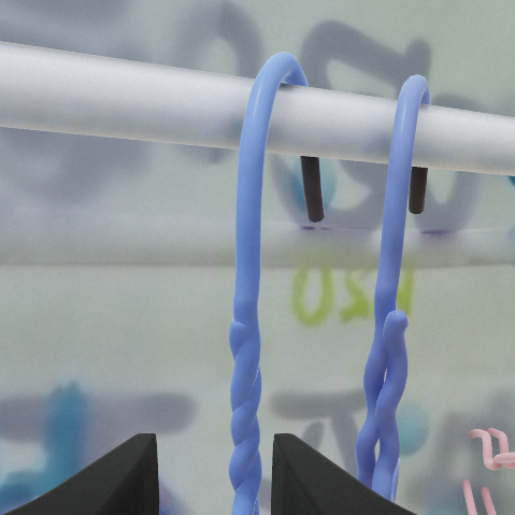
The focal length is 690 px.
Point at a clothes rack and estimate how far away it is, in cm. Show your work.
Location: (31, 100)
Endpoints: (54, 132), (66, 51)
Size in pixels = sqrt((66 - 54)**2 + (132 - 51)**2) = 82 px
True size ~ 1.2 cm
Depth = focal length * true size / size in pixels = 690 * 1.2 / 82 = 10.1 cm
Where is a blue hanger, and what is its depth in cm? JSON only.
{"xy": [248, 192], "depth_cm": 10.8}
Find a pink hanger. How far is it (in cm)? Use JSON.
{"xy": [498, 459], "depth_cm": 30.7}
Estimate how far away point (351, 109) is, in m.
0.126
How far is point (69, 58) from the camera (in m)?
0.104
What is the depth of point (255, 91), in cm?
11.1
